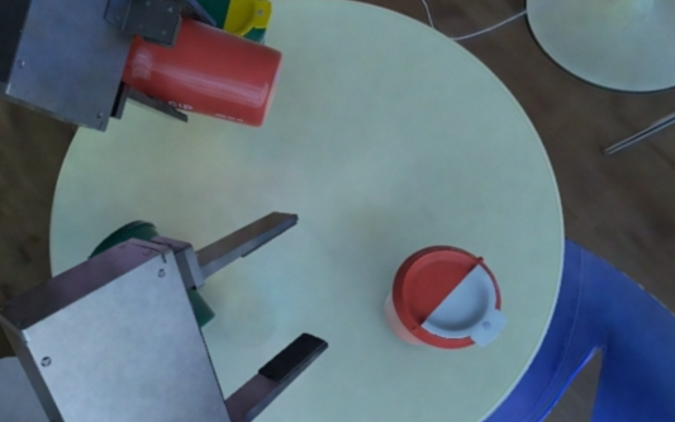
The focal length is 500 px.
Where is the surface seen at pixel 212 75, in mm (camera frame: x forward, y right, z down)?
(395, -105, -109)

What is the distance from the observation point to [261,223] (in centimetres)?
33.3

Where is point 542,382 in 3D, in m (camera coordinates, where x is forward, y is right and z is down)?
(0.788, 0.278, 0.246)

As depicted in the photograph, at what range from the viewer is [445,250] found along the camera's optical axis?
0.46m

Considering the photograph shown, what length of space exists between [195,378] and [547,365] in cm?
63.6

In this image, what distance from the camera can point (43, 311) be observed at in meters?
0.21

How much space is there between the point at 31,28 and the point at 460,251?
366mm

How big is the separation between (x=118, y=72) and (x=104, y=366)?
0.21 metres

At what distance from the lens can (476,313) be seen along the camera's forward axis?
447mm

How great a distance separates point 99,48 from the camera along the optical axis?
30.9 centimetres

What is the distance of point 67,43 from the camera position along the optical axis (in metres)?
0.28

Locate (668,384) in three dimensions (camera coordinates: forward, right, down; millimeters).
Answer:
(627, 344, 190)

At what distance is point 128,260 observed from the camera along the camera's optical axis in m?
0.24

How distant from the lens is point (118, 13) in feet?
1.03

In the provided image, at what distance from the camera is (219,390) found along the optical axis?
28.5 centimetres
